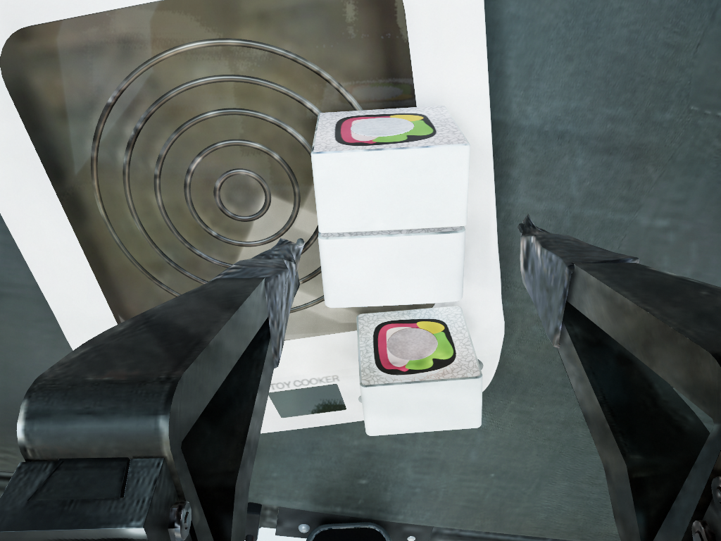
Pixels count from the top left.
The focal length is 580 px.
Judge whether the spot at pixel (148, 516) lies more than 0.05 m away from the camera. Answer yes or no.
Yes

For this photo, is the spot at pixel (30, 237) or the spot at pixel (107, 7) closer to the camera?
Pretty sure it's the spot at pixel (107, 7).

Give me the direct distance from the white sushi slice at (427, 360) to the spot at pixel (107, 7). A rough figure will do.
Roughly 0.13 m.

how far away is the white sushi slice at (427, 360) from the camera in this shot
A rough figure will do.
0.18 m from the camera.

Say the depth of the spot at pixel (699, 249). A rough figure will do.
About 0.23 m from the camera.

